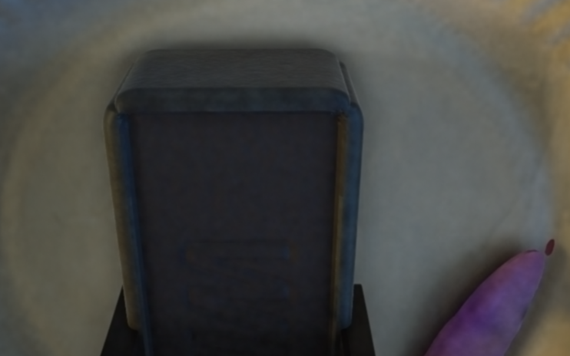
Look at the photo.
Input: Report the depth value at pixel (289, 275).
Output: 14.7 centimeters
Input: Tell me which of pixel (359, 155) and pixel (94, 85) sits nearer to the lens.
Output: pixel (359, 155)
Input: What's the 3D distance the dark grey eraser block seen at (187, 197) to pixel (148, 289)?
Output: 2.5 centimeters
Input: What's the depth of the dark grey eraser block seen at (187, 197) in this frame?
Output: 13.8 centimeters
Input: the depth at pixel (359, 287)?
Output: 16.5 centimeters
